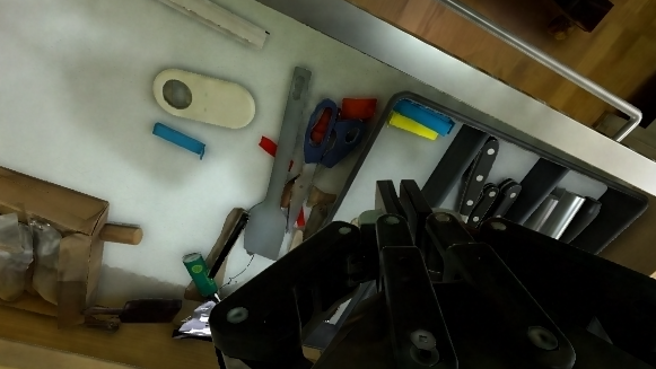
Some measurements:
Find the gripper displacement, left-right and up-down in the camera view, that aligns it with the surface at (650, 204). right by 13.9 inches, down by 4.3 inches
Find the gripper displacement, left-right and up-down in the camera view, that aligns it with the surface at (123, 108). left by 10.1 inches, up by 0.0 inches
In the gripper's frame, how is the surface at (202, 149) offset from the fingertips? left by 6.9 inches, down by 1.7 inches, forward by 8.4 inches
